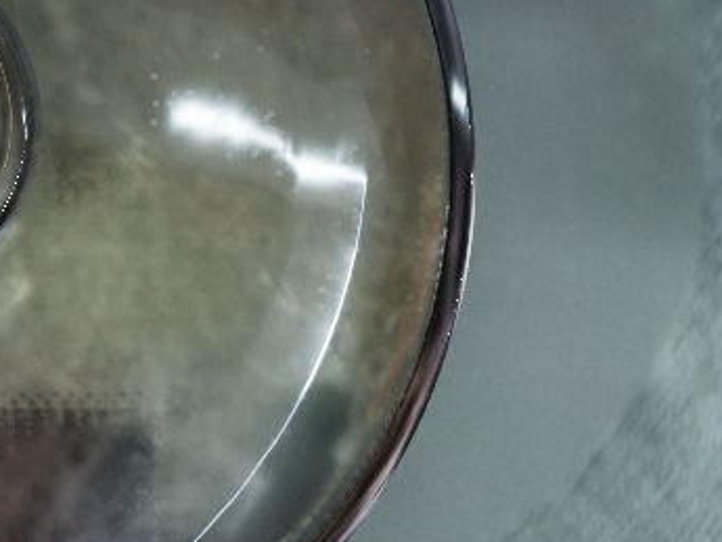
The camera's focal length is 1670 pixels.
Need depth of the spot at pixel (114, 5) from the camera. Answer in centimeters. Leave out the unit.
14.8
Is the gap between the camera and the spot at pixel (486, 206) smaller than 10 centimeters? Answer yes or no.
No
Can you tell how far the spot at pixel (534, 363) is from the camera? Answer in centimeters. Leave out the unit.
21.9
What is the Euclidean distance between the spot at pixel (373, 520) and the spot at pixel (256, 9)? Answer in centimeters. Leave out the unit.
8.5
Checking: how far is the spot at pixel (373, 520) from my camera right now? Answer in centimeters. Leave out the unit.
21.4
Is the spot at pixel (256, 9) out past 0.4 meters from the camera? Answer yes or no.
No
